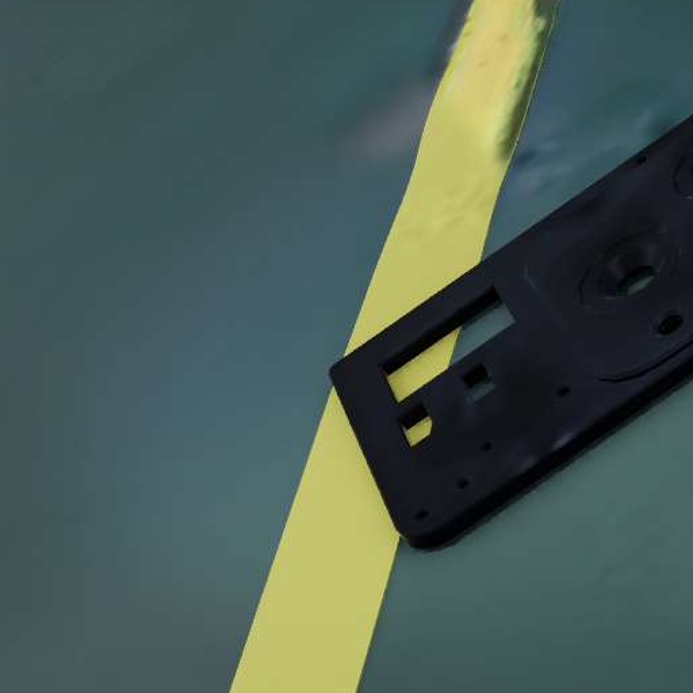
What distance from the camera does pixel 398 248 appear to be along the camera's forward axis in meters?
0.347

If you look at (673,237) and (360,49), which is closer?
(673,237)

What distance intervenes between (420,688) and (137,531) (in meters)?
0.075

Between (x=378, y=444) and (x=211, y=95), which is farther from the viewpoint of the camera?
(x=211, y=95)

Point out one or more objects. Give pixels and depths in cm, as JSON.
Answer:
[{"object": "black plate", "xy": [598, 359], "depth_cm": 28.8}]

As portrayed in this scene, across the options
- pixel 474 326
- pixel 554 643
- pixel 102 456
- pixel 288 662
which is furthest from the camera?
pixel 102 456

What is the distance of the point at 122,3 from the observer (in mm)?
500

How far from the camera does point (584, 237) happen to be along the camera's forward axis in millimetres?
312

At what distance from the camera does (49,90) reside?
486 millimetres

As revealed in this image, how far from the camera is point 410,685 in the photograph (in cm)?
26.9

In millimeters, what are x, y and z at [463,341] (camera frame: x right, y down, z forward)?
(16, -1, 318)

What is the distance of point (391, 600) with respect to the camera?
0.930ft

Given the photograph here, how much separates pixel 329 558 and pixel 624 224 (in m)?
0.061

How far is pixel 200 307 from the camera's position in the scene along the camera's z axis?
37.1 centimetres

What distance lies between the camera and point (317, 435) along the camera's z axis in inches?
12.64

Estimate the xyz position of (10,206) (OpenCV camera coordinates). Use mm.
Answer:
(-66, -28, 450)

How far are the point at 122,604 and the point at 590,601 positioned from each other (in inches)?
3.25

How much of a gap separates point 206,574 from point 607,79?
0.101m
